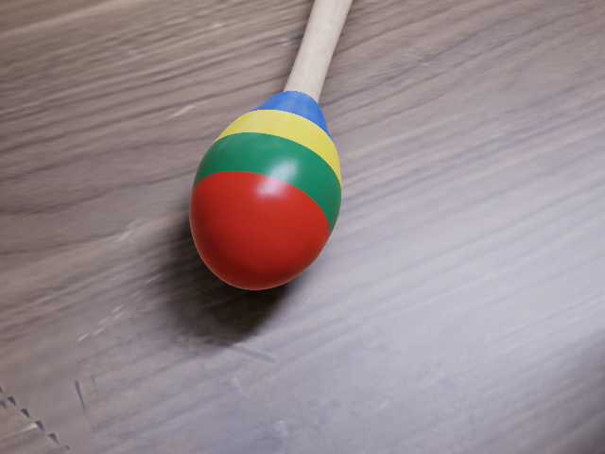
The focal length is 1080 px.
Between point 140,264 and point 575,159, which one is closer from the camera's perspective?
point 140,264

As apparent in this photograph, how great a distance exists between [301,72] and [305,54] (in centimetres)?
1.1

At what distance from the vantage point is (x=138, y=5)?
0.483 m

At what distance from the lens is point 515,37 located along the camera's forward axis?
49.5 cm

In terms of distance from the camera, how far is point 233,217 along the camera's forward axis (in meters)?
0.386

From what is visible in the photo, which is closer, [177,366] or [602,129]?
[177,366]

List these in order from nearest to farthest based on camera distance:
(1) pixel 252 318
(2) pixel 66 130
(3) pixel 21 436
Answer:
(3) pixel 21 436, (1) pixel 252 318, (2) pixel 66 130

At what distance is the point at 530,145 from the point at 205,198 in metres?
0.158

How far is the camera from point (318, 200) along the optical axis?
0.395m

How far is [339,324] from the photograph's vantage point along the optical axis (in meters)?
0.428

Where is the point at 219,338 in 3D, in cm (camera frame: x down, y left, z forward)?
(4.3, 3.2, 42.2)

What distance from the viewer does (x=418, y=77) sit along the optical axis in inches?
18.93

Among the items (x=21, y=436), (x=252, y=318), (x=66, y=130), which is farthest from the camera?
(x=66, y=130)

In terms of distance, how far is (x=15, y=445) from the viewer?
1.304ft

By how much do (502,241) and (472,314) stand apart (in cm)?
3.6

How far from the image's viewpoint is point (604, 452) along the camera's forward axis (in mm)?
416

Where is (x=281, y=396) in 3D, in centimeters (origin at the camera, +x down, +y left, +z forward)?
(6.5, 0.8, 41.4)

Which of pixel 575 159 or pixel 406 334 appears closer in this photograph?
pixel 406 334

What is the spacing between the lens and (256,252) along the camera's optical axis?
387mm

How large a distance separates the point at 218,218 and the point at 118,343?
0.227ft

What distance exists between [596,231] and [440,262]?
7.0 centimetres

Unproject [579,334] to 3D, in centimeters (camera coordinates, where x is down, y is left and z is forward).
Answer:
(4.3, -11.2, 43.6)

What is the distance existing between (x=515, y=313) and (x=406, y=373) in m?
0.053
